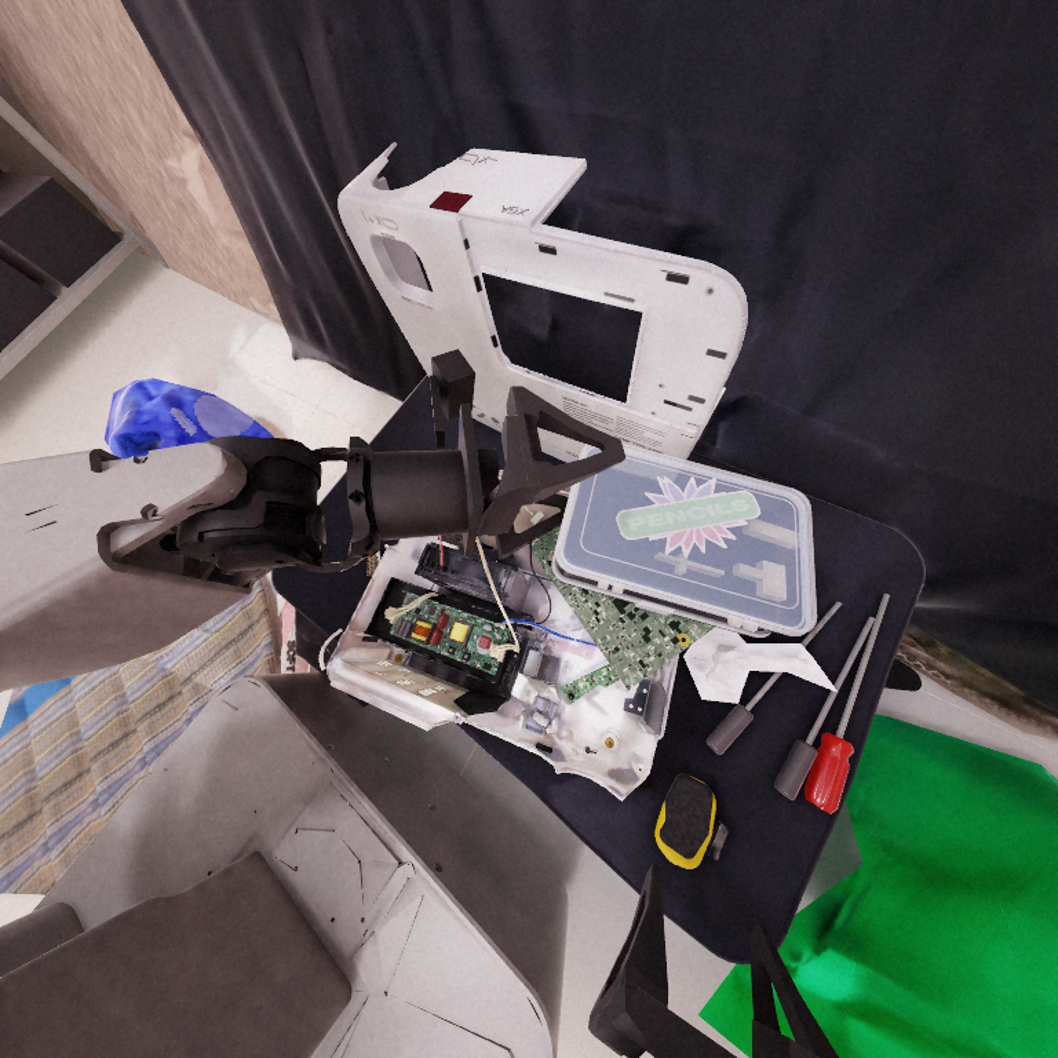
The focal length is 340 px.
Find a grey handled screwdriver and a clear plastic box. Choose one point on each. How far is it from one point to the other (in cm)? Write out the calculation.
Grey handled screwdriver: at (801, 759), depth ~ 28.4 cm
Clear plastic box: at (706, 522), depth ~ 23.5 cm
Gap in the image plane ~ 22.1 cm
Depth gap = 28.4 - 23.5 = 4.9 cm
Total distance = sqrt(gap in the image plane**2 + depth gap**2) = sqrt(22.1**2 + 4.9**2) = 22.6 cm
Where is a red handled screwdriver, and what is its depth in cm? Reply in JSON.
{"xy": [834, 758], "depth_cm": 27.8}
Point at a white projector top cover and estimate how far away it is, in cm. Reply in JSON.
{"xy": [480, 215], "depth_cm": 20.8}
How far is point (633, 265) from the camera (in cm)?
18.4
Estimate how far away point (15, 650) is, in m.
0.15
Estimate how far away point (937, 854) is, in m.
0.38
